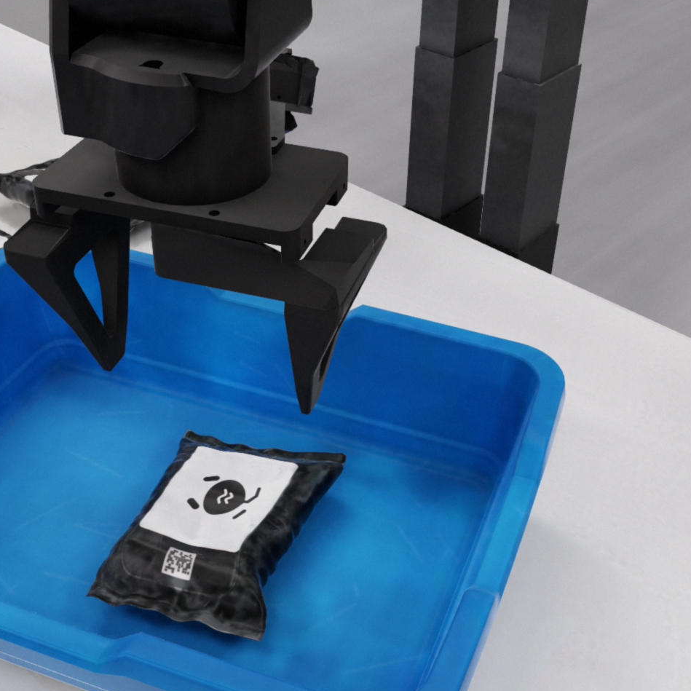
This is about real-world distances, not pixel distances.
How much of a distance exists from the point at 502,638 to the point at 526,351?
0.451 ft

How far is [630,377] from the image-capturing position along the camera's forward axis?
624mm

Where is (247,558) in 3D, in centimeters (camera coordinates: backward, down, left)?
(-46.8, 9.5, 4.4)

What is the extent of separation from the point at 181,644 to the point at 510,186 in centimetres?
64.4

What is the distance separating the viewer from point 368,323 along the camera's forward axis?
535 mm

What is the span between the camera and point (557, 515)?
53.1 centimetres

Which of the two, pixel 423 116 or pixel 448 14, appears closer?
pixel 448 14

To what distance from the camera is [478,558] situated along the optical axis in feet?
1.391

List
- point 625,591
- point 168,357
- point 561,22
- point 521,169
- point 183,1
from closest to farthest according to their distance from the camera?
point 183,1
point 625,591
point 168,357
point 561,22
point 521,169

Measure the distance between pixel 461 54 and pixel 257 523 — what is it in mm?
629

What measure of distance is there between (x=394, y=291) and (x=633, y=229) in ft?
5.521

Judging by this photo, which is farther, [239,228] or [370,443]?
[370,443]

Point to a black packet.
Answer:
(247, 495)

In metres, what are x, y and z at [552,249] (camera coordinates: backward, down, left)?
(-1.082, -0.101, -0.217)

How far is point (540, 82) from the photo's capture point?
3.026 feet

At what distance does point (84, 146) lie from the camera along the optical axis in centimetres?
40.0

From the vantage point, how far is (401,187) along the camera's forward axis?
7.818 feet

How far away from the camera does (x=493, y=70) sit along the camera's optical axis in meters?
1.032
